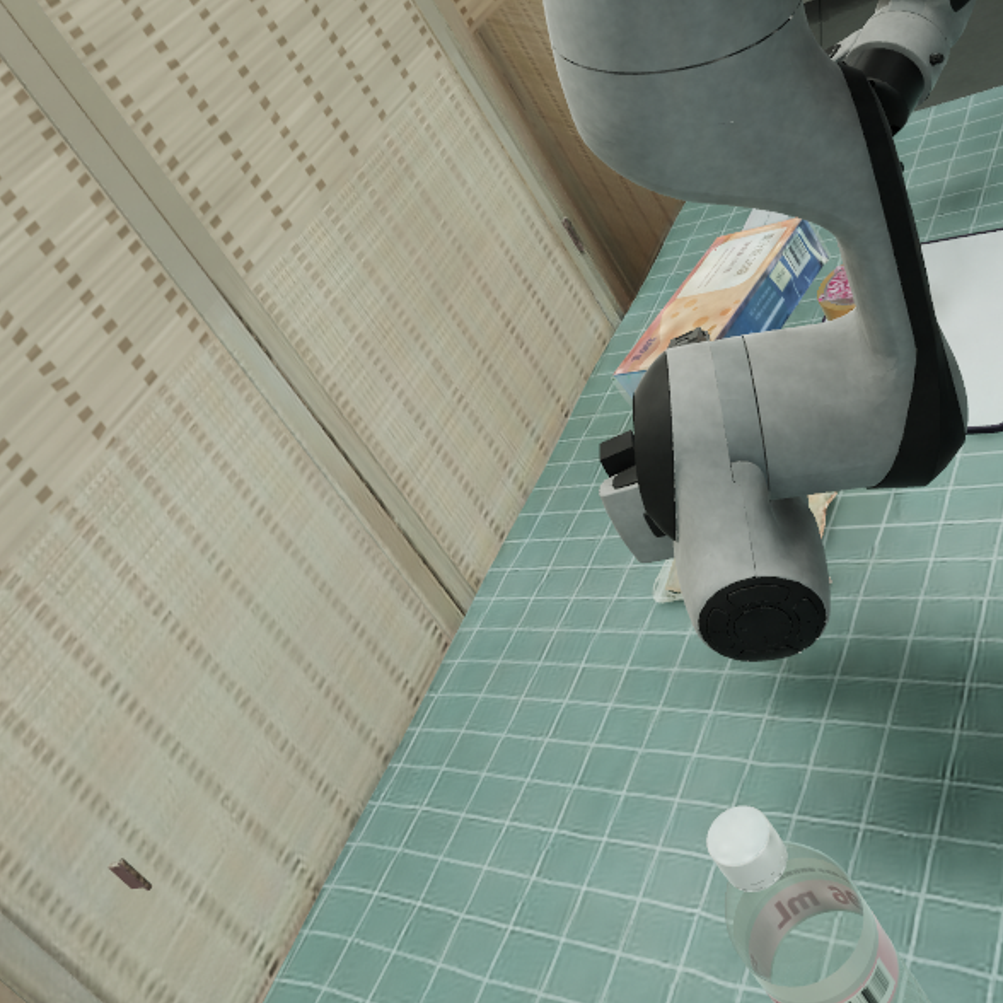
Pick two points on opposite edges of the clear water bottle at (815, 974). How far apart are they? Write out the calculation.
Real size: about 6.3 cm
Opposite edges: (773, 1002), (883, 931)
Apparent size = sqrt((883 - 773)^2 + (1002 - 931)^2) = 131 px
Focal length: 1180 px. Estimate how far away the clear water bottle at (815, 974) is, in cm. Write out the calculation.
Depth = focal length * real size / apparent size = 1180 * 6.3 / 131 = 56.7 cm
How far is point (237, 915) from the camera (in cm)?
92.1
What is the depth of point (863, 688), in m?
0.842
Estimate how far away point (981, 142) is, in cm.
135.3
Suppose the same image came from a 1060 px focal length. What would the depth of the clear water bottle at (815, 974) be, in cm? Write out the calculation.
Depth = focal length * real size / apparent size = 1060 * 6.3 / 131 = 51.0 cm
